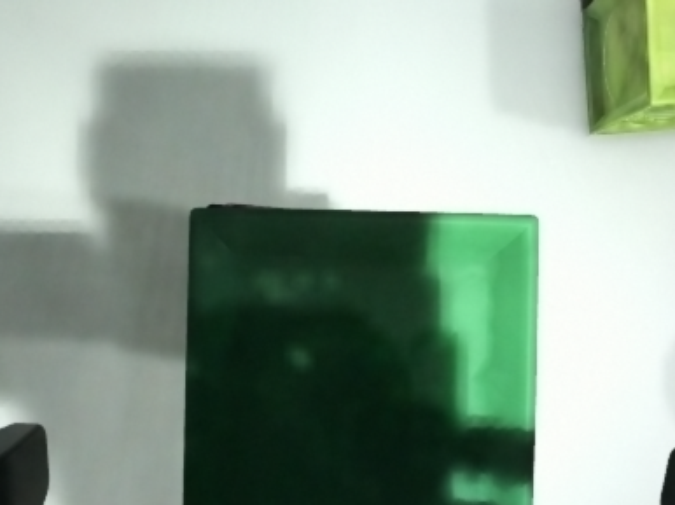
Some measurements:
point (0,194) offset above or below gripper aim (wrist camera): Up: 0.1 cm.
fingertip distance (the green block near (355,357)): 1.8 cm.
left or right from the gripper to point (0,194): Left.
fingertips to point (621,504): 26.8 cm.
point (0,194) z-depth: 33.1 cm.
